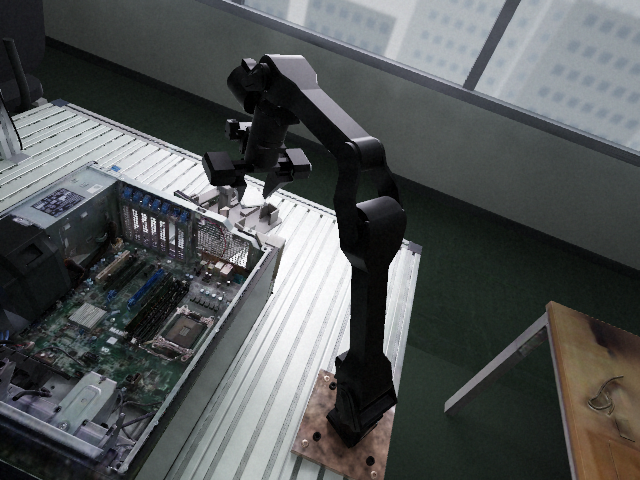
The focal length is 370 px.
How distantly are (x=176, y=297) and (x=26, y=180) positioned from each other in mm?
513

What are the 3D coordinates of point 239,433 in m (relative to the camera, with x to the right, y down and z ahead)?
(-0.130, 0.313, 0.606)

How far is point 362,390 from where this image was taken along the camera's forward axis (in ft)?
1.752

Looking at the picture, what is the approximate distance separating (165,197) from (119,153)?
460mm

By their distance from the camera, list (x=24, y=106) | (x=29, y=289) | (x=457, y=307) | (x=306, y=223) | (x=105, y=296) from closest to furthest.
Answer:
(x=29, y=289), (x=105, y=296), (x=306, y=223), (x=24, y=106), (x=457, y=307)

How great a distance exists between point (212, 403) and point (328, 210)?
2.041ft

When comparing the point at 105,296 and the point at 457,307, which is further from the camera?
the point at 457,307

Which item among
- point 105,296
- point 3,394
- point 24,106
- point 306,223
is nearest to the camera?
point 3,394

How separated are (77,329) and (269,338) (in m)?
0.333

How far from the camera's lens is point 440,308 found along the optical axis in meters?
2.086

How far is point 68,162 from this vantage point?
3.170 ft

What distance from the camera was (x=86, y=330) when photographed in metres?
0.640

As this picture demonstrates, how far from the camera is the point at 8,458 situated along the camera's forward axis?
0.375 m

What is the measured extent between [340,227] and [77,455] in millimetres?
375

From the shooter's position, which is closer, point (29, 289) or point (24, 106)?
point (29, 289)

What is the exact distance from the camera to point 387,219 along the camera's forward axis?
447 millimetres

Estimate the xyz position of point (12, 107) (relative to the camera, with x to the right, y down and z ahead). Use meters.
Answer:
(-1.405, -0.605, 1.709)

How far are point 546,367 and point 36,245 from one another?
224.1 centimetres

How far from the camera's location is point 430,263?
7.697 feet

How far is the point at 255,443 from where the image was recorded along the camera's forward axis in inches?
23.67

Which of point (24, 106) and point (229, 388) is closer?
point (229, 388)

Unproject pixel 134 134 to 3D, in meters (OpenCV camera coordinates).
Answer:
(-0.558, -0.317, 1.126)

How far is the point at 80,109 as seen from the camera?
1.150 m
